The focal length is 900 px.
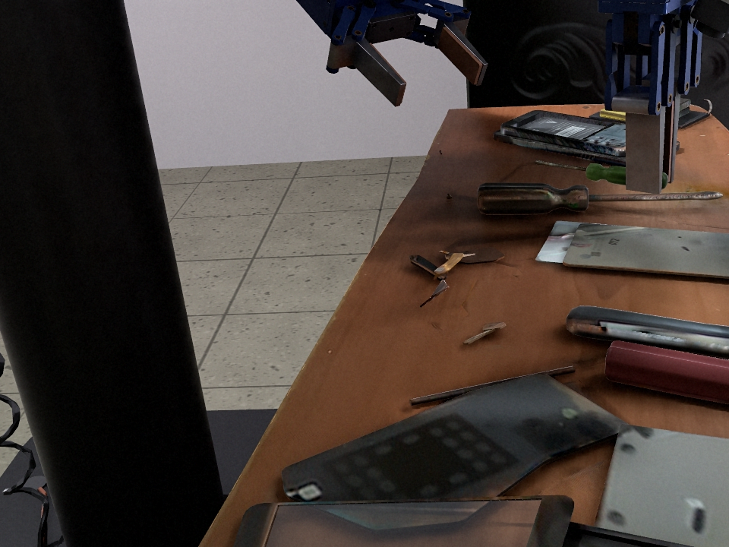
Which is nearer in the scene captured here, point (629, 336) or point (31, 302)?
point (629, 336)

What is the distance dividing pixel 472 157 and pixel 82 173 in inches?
12.45

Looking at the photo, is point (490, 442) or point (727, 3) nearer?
point (490, 442)

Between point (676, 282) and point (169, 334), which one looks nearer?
point (676, 282)

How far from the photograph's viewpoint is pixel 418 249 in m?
0.602

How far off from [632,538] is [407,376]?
157 millimetres

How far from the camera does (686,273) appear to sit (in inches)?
20.67

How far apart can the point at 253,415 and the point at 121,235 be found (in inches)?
18.08

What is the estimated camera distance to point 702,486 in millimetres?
356

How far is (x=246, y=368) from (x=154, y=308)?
122.0 centimetres

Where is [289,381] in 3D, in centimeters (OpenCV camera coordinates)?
(-15.8, 22.9, 190.8)

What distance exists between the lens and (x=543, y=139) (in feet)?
2.490

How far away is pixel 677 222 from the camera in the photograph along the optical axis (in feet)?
1.983

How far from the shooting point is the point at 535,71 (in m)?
1.047

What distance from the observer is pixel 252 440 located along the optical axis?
1.087 m

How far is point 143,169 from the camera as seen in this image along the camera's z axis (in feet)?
2.432

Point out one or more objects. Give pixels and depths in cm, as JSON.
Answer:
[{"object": "dark grey phone back cover", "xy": [439, 454], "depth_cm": 39.1}, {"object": "green screwdriver", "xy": [592, 174], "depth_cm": 58.6}, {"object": "black phone", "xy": [550, 131], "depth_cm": 77.7}]

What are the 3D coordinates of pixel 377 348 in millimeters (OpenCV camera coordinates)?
(7, 41, 488)
